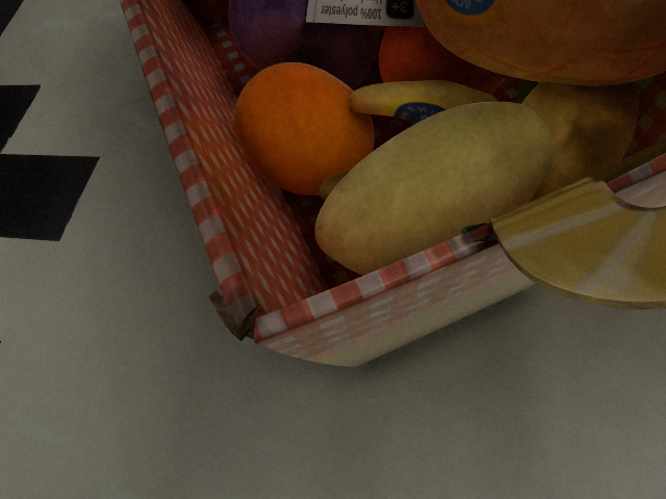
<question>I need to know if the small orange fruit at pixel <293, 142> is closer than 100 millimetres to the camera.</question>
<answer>no</answer>
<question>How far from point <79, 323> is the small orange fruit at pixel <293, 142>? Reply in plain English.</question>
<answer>Best guess: 119 millimetres.</answer>
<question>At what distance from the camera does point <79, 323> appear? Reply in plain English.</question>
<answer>223 millimetres or so.</answer>
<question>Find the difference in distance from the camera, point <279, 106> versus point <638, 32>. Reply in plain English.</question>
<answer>Depth difference is 56 millimetres.</answer>
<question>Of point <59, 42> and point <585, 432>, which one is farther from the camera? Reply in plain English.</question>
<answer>Point <59, 42> sits farther back.</answer>
